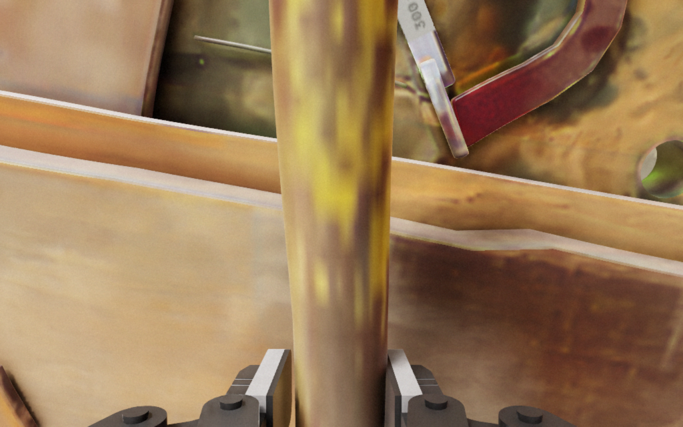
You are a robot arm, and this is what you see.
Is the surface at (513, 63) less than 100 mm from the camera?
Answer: nope
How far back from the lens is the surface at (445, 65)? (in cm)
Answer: approx. 20.9 cm
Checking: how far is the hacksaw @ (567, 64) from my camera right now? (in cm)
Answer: approx. 21.1 cm
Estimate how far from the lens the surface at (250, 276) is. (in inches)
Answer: approx. 6.9 in
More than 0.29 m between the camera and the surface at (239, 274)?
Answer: nope
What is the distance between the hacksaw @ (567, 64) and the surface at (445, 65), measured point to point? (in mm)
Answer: approx. 54 mm
